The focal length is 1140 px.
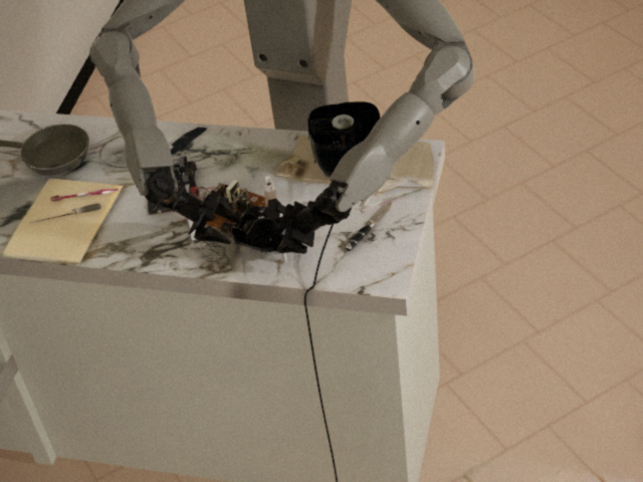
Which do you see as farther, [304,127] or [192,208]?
[304,127]

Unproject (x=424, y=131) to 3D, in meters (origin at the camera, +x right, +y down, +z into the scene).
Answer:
(0.244, -0.260, 2.703)

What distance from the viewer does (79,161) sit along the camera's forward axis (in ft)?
10.592

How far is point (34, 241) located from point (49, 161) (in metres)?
0.335

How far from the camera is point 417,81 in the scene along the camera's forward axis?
8.900ft

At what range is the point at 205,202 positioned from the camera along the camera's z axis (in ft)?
9.062

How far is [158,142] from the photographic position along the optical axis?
2.835 meters

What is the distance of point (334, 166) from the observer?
3.026 m

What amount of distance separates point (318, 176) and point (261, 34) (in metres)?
0.411

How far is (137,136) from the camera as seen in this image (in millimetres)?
2824

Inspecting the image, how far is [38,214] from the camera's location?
3.108 metres

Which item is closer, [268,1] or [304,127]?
[268,1]

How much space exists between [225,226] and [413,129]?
1.949 ft

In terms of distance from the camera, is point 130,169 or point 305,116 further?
point 305,116

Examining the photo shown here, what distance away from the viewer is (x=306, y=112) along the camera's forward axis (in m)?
3.297

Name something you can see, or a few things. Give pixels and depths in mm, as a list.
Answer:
- frying pan (36, 155): 3300 mm
- kitchen knife (354, 239): 2896 mm
- pale yellow rectangular sheet (55, 238): 3029 mm
- flat black strip (189, 135): 3298 mm

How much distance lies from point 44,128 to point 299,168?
78.2 cm

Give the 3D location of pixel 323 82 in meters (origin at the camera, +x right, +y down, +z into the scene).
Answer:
(0.004, -0.441, 3.182)
